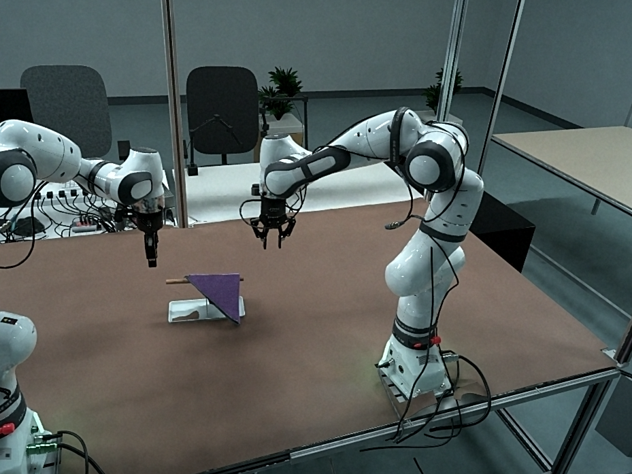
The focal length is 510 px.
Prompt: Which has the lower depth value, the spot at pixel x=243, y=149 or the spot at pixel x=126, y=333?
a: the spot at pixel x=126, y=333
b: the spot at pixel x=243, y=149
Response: a

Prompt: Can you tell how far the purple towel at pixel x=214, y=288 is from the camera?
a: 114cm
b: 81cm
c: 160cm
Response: c

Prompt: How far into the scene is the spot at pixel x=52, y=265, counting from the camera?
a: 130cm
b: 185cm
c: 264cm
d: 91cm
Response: b

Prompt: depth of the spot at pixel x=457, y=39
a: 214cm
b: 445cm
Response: a

